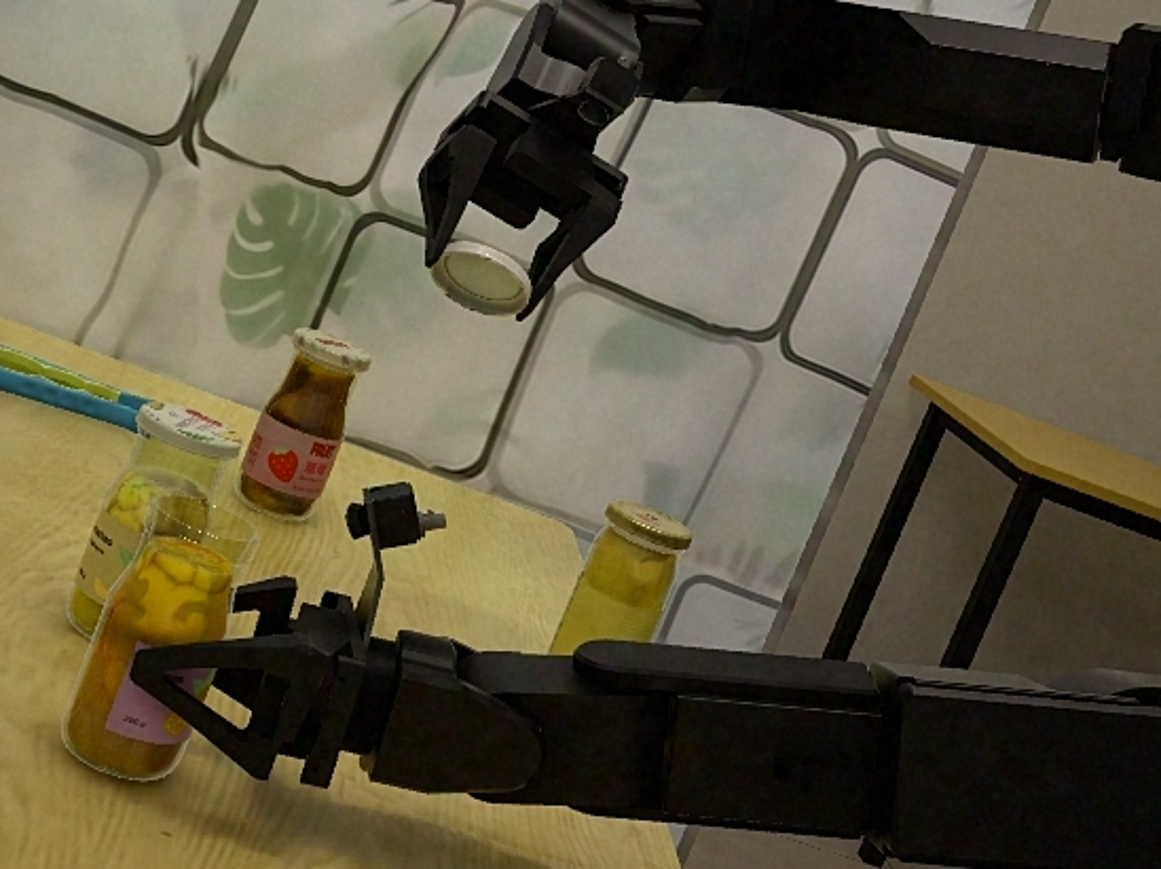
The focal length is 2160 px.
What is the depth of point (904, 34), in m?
1.53
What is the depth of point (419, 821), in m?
1.10
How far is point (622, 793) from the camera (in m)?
1.05
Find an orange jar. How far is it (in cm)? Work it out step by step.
Location: (98, 713)
Edge pixels: (110, 773), (210, 503)
Size in the image = √((210 − 110)² + (773 − 503)²) = 288 px
Actual size ≈ 13.5 cm
Distance = focal length × actual size / size in the image = 2160 × 13.5 / 288 = 101.2 cm
